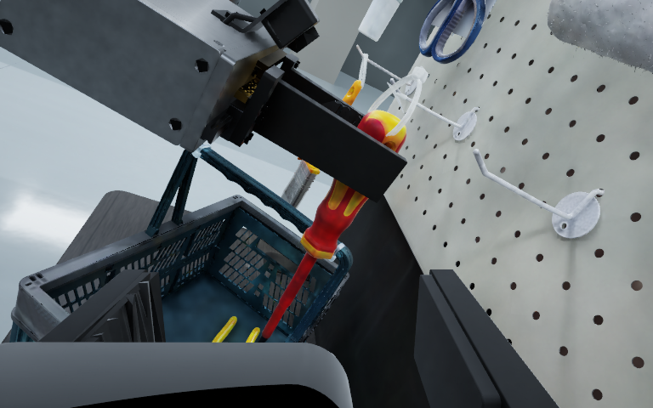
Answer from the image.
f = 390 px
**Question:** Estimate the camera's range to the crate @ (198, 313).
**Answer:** roughly 54.7 cm

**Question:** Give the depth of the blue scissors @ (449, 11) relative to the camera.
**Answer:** roughly 34.0 cm

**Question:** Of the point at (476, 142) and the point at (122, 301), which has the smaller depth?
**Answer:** the point at (122, 301)

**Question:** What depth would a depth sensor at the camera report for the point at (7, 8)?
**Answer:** roughly 14.2 cm

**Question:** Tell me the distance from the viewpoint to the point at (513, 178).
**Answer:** roughly 32.7 cm

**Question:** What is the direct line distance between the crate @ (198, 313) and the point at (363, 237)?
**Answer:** roughly 26.0 cm

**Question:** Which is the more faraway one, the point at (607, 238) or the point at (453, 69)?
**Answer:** the point at (453, 69)

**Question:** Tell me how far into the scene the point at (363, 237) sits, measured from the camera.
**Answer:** roughly 58.6 cm

